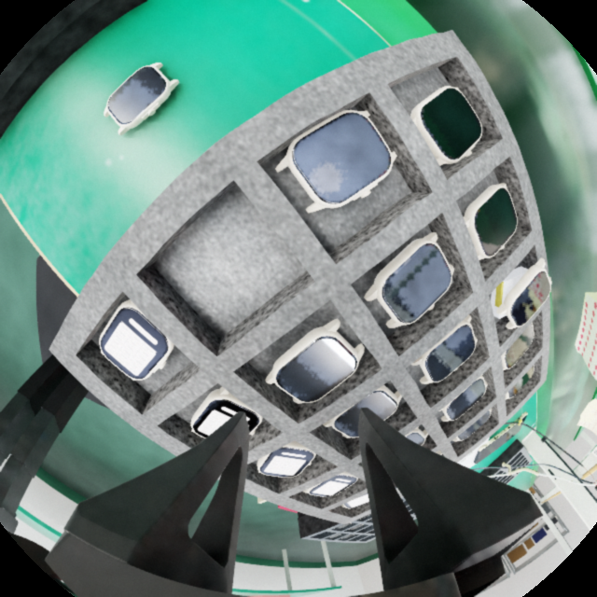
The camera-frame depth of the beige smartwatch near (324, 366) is 14.1 cm.
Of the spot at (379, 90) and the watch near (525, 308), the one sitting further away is the watch near (525, 308).
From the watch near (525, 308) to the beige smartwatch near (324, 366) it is 15.7 cm.
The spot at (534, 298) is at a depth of 13.5 cm.
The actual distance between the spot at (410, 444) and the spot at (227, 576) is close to 7.6 cm.
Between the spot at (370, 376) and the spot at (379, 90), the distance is 15.0 cm.
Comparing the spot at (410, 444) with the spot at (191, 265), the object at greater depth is the spot at (191, 265).
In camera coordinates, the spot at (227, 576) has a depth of 4.7 cm.
